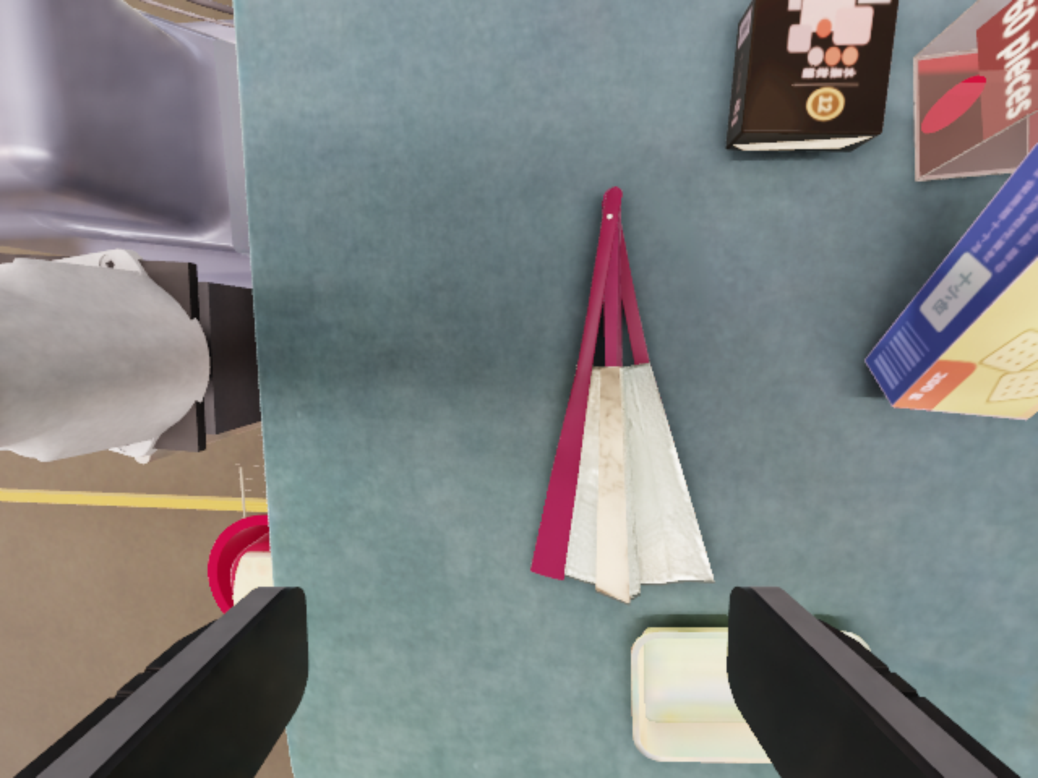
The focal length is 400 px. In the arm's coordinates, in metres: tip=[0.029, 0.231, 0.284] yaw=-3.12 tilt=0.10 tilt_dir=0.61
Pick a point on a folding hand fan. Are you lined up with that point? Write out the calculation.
Folding hand fan: at (615, 427)
Where the gripper would land: (545, 397)
Gap right in the picture ≈ 0.056 m
Gap up in the picture ≈ -0.018 m
Picture right, in the arm's axes = (cos(yaw), sin(yaw)) = (cos(-3.12), sin(-3.12)) = (-1.000, -0.022)
Picture up, in the arm's axes = (-sin(yaw), cos(yaw)) = (0.022, -1.000)
Move = gap right · picture right + gap up · picture up = 0.056 · (-1.000, -0.022) + (-0.018) · (0.022, -1.000) = (-0.056, 0.017) m
Target = tip + move = (0.029, 0.231) + (-0.056, 0.017) = (-0.027, 0.248) m
Distance to move = √((-0.056)² + 0.017²) = 0.059 m
Lined up (within 0.02 m)? 0.059 ≥ 0.02, so no
